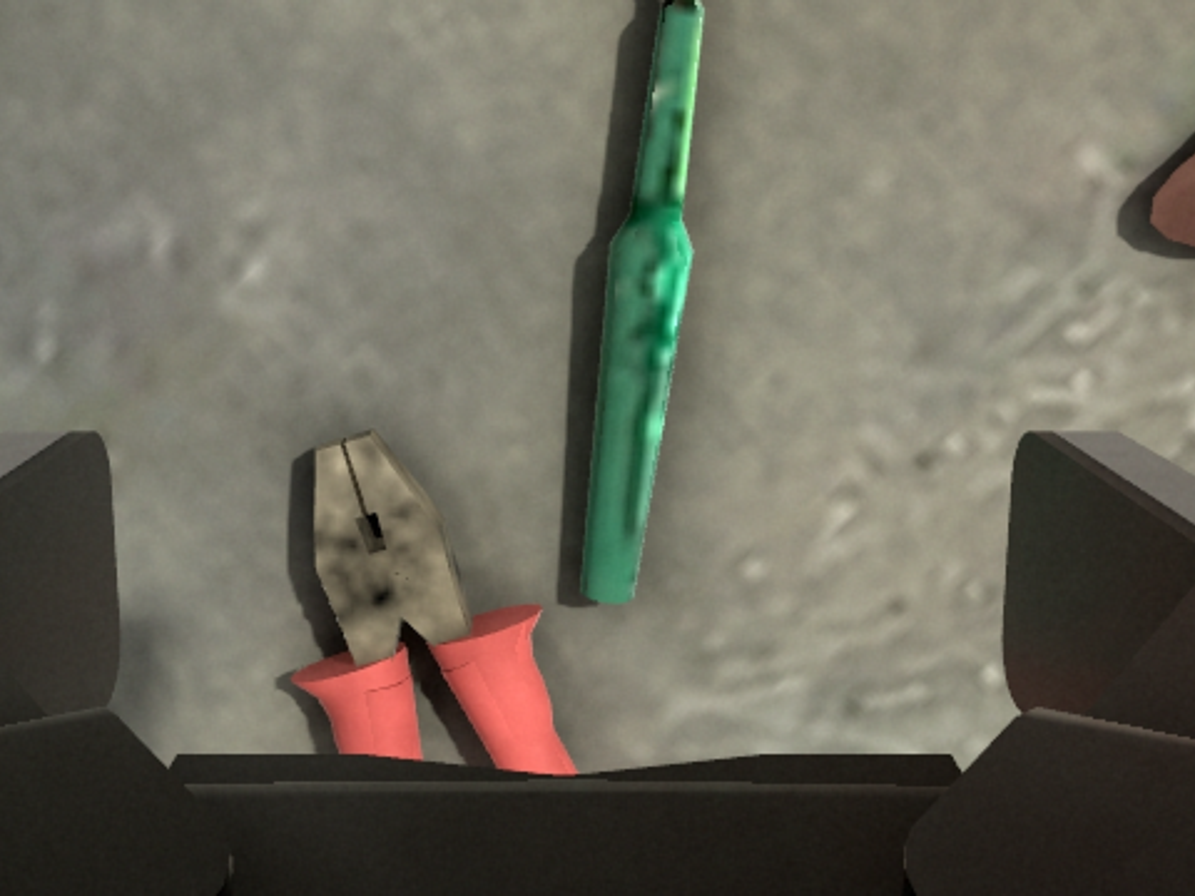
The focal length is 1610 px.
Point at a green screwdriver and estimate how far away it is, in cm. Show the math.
Pixel: (626, 347)
Edge pixels: (605, 293), (684, 307)
Span in the image = √((684 − 605)² + (307 − 293)²) = 80 px
True span ≈ 1.5 cm
Depth = focal length × true span / span in the image = 1610 × 1.5 / 80 = 30.2 cm
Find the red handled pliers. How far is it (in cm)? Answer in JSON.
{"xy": [367, 715], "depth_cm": 32.2}
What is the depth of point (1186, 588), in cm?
9.3
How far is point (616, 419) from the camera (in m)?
0.307
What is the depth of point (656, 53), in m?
0.292
